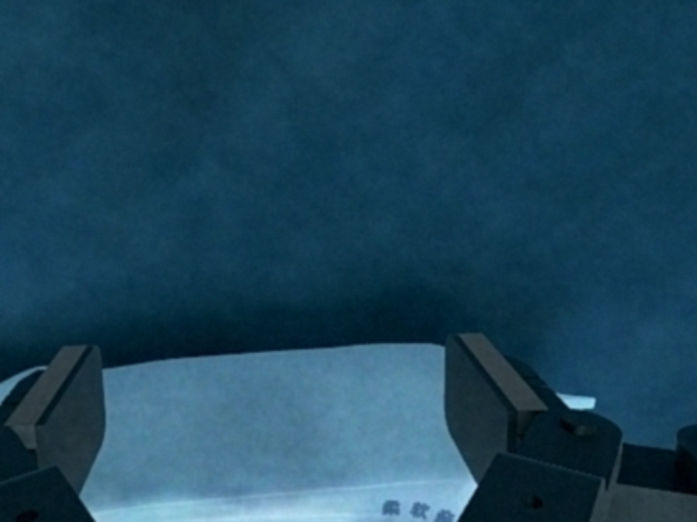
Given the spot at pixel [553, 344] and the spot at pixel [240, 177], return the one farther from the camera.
The spot at pixel [553, 344].
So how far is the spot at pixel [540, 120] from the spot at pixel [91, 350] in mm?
142mm.
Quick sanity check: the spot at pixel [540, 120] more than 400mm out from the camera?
No.
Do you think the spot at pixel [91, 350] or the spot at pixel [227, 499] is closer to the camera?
The spot at pixel [91, 350].
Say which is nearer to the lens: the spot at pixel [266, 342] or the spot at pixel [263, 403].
The spot at pixel [263, 403].
